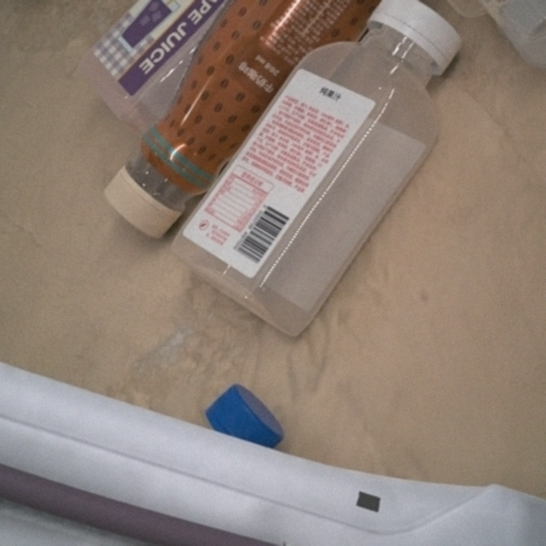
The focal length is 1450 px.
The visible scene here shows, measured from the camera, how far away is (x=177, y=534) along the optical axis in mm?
303

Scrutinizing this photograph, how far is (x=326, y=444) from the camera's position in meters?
0.60

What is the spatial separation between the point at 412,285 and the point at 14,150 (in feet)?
0.97

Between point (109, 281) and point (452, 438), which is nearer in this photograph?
point (452, 438)

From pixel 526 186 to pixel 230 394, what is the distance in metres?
0.15

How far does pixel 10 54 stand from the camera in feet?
2.81

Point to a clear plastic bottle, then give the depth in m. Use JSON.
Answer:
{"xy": [263, 221], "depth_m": 0.616}

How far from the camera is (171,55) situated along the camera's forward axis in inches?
27.67

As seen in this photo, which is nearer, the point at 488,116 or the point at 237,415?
the point at 237,415

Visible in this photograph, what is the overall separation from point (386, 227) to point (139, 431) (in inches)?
12.91

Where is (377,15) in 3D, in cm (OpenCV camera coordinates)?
(4.6, -11.2, 63.5)

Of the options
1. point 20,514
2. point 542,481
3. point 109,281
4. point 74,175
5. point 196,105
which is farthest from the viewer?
point 74,175

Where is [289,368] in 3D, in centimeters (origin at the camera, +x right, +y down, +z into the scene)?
(0.7, 4.1, 62.5)

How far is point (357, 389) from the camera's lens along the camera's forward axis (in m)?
0.60

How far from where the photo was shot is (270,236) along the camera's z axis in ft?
2.00

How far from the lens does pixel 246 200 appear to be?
24.71 inches

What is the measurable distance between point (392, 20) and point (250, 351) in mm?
157

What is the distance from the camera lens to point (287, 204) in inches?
24.13
